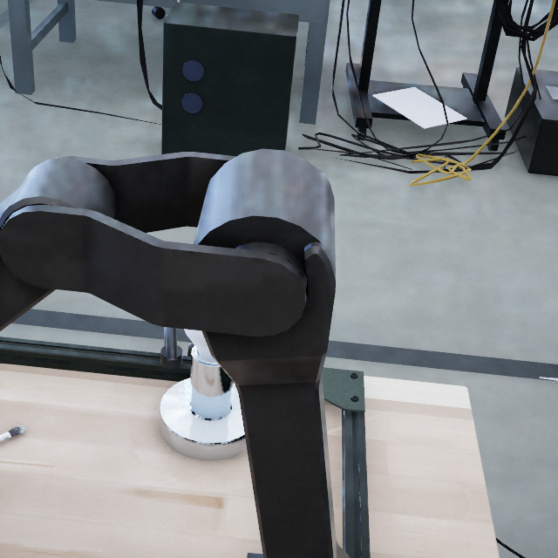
[request] Please report the distance between the lens and pixel (342, 325). Tell me briefly.
[reply] 2.28 metres or so.
[request] Which one is closer to the lens, pixel (92, 343) or pixel (348, 541), in this image? Tell me briefly.
[reply] Closer: pixel (348, 541)
[request] From where this photo was taken, how far away is pixel (425, 303)? Tell me briefly.
[reply] It's 2.40 metres away.
[request] Guess how far pixel (445, 318) is from the lens. Tell me briefly.
[reply] 2.35 metres, roughly.
[request] I want the one farther from the camera, pixel (540, 436) or pixel (310, 253). Tell me briefly.
[reply] I'd go with pixel (540, 436).
[request] How much distance lies between pixel (92, 343) and pixel (342, 325), point to point? Tell me briefly.
[reply] 0.64 metres or so.
